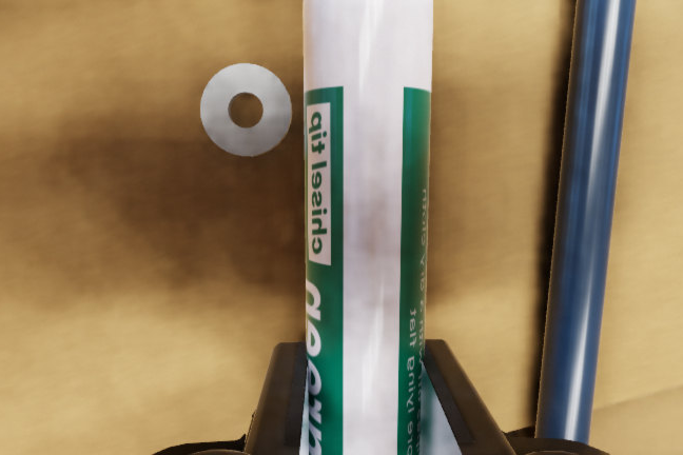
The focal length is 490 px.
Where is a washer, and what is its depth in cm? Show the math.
Location: (240, 83)
Opposite edges: (212, 77), (279, 143)
Apparent size = sqrt((279 - 212)^2 + (143 - 77)^2) = 94 px
Physical size: about 1.8 cm
Distance = focal length * physical size / apparent size = 490 * 1.8 / 94 = 9.4 cm
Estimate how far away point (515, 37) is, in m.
0.097
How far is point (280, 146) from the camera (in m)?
0.099
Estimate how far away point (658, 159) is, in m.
0.099
